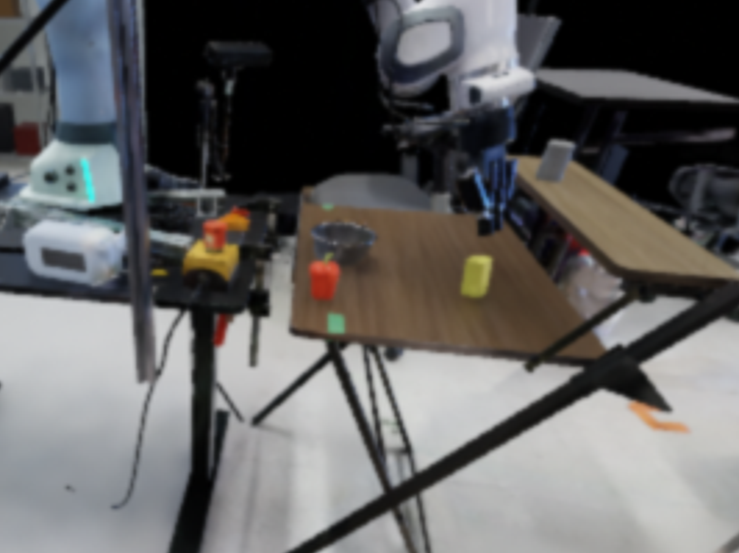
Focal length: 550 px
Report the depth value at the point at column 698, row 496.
1.831 m
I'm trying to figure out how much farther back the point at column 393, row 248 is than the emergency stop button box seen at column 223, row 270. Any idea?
0.323 m
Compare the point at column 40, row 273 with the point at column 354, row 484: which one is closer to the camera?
the point at column 40, row 273
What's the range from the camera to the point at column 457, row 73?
0.961 m
